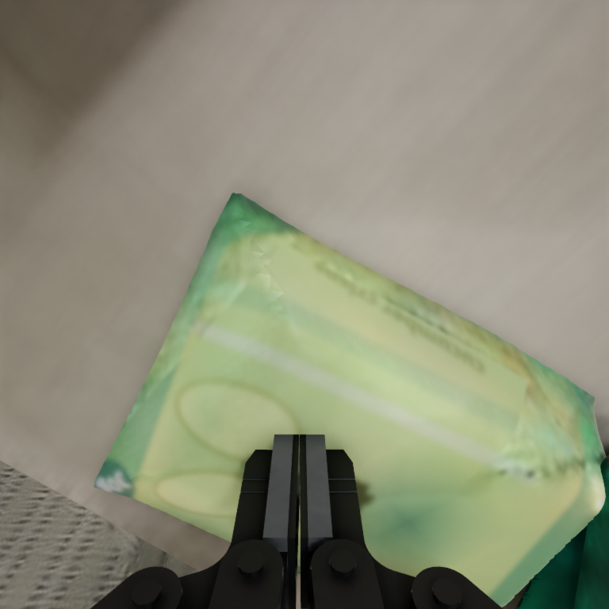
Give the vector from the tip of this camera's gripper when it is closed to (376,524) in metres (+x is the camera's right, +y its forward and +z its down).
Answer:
(0.022, 0.011, 0.019)

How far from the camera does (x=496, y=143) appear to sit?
12.3cm

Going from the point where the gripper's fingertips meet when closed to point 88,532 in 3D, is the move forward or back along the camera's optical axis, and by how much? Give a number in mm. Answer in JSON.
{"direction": "forward", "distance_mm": 420}

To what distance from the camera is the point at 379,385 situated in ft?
0.40

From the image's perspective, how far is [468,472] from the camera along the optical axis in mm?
133

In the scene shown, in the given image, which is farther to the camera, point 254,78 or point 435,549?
point 435,549

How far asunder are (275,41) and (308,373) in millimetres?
80

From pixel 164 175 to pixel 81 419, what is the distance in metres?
0.09

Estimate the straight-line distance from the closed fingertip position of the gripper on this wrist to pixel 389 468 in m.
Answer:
0.03

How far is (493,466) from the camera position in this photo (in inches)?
5.21

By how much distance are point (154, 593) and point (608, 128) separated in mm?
145

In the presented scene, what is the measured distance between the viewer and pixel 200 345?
0.14 m

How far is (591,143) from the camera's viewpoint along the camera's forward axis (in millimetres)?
123

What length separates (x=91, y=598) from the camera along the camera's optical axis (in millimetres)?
480

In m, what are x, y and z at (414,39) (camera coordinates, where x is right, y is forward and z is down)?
(0.026, 0.114, -0.062)

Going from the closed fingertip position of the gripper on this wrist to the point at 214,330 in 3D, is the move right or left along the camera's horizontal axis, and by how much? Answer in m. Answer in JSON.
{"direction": "left", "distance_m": 0.023}

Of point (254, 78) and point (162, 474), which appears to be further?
point (162, 474)

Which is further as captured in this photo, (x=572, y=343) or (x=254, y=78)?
(x=572, y=343)

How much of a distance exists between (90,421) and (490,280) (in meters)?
0.13

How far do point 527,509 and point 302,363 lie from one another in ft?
0.26

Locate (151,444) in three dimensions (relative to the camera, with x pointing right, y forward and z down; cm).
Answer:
(-4.8, 15.0, 4.3)

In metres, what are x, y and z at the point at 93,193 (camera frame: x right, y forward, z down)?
(-0.056, 0.129, -0.029)

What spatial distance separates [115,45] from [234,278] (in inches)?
2.44

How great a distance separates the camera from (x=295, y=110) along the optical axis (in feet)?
0.39

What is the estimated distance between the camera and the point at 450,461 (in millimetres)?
132
